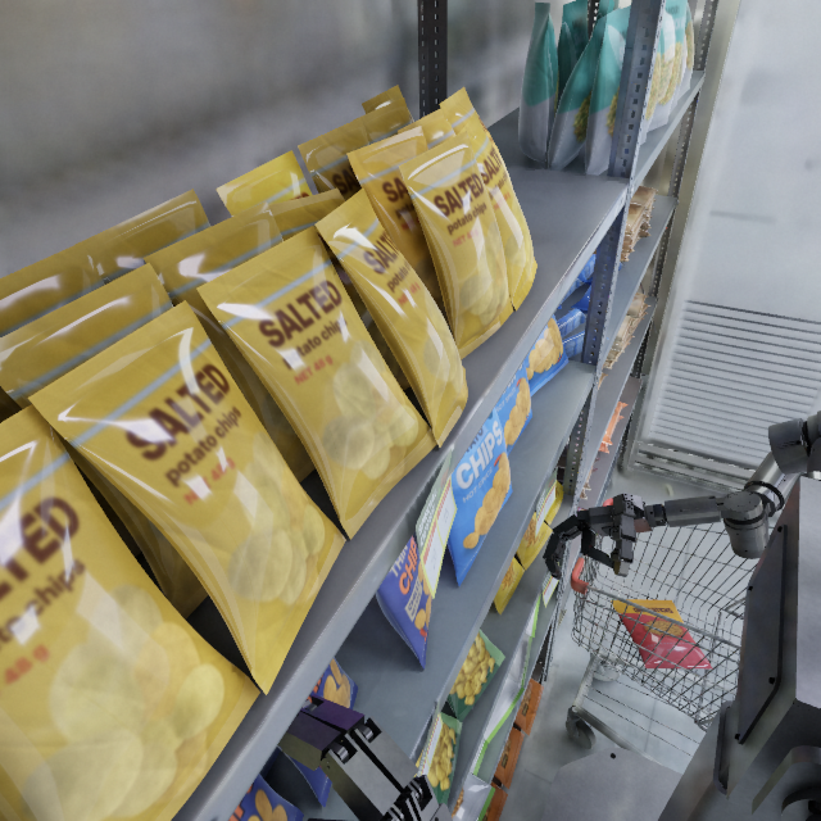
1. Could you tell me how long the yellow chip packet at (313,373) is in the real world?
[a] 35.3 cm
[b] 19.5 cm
b
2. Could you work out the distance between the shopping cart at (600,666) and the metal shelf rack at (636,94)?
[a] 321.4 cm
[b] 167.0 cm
b
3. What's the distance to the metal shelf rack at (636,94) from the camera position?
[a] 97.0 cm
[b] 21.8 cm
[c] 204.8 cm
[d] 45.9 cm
a
